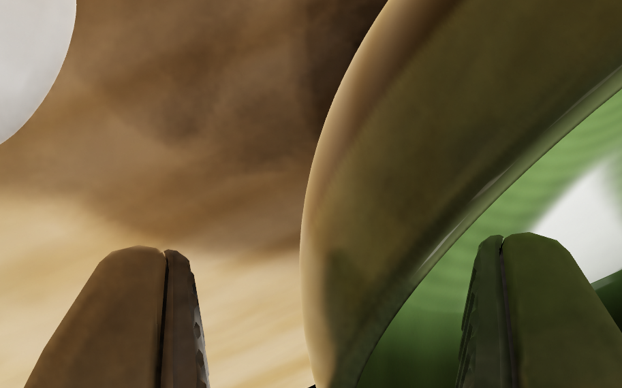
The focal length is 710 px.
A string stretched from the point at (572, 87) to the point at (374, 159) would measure 3.1 centimeters.
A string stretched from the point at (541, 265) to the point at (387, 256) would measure 4.6 centimeters.
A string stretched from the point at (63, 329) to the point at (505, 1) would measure 8.6 centimeters.
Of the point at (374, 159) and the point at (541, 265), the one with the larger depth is the point at (541, 265).
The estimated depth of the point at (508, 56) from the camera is 8.1 centimeters.
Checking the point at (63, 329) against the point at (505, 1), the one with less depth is the point at (505, 1).
